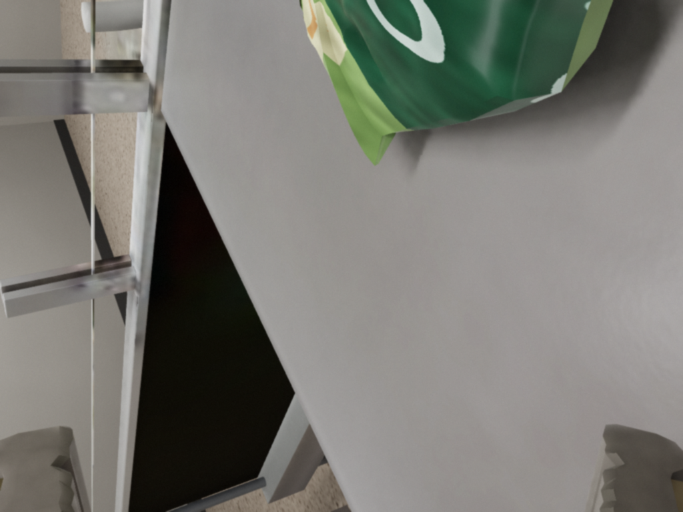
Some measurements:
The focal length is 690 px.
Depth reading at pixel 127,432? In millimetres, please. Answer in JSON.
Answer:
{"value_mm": 1307}
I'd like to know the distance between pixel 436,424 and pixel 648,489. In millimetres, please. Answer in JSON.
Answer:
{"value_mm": 273}
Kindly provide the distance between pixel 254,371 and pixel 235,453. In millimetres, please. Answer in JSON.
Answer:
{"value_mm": 415}
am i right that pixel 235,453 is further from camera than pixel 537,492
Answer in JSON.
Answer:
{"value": true}
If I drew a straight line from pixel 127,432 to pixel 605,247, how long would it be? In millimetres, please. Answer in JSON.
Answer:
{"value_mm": 1213}
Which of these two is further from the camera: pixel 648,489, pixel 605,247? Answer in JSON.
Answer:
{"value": "pixel 605,247"}
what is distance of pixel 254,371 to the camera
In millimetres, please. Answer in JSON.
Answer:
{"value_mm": 1374}
